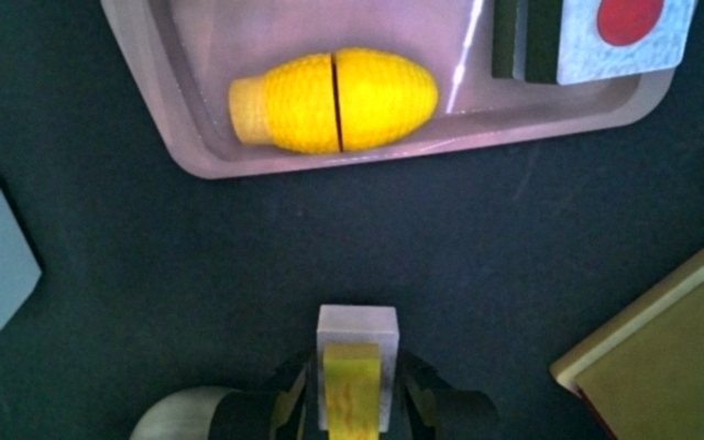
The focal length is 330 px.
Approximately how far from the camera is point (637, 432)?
167mm

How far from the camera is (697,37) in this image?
143 mm

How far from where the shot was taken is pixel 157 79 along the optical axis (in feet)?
0.449

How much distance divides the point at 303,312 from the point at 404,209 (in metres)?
0.087

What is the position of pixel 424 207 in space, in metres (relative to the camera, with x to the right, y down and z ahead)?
(0.037, -0.007, 0.173)

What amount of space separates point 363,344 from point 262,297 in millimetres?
72

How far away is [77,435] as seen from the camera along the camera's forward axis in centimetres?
24.0

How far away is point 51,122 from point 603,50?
221mm

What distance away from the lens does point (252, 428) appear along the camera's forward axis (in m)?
0.106

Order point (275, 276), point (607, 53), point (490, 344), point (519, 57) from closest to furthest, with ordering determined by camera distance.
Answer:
1. point (607, 53)
2. point (519, 57)
3. point (275, 276)
4. point (490, 344)

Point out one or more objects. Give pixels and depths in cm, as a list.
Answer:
- yellow toy corn [299,102]: 11.6 cm
- yellow block [349,399]: 15.5 cm

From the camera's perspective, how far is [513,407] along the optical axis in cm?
23.3

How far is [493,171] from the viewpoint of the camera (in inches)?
6.52

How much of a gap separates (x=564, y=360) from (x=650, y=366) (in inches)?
1.65

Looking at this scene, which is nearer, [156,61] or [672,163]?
[156,61]

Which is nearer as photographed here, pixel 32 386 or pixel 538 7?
pixel 538 7

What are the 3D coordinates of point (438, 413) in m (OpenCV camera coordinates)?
(0.028, 0.063, 0.109)

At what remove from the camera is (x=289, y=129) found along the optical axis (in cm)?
12.2
